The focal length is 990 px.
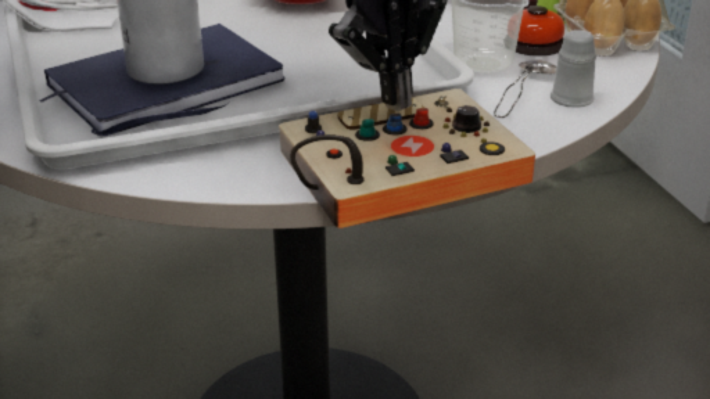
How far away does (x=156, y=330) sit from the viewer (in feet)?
6.137

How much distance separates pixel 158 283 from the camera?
1995mm

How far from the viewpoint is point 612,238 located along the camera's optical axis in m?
2.118

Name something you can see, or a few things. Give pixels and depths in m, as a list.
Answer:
- notebook [219, 78]: 1.035 m
- grey shaker [567, 74]: 1.012 m

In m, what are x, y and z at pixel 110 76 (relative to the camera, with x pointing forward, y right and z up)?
(1.039, -0.256, 0.129)

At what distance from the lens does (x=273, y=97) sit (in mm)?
1038

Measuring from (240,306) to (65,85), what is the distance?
3.168 ft

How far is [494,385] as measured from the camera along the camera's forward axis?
1736 mm

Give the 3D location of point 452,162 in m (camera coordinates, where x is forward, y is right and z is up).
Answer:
(0.873, 0.086, 0.032)

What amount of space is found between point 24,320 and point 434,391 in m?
0.797

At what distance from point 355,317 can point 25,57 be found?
95.8 centimetres

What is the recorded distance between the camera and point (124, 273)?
6.641ft

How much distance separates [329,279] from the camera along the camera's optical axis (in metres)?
2.003

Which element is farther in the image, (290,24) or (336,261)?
(336,261)

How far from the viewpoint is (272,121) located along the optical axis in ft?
3.131

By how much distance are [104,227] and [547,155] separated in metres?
1.427

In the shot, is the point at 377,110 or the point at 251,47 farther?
the point at 251,47

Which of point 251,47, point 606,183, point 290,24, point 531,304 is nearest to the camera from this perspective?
point 251,47
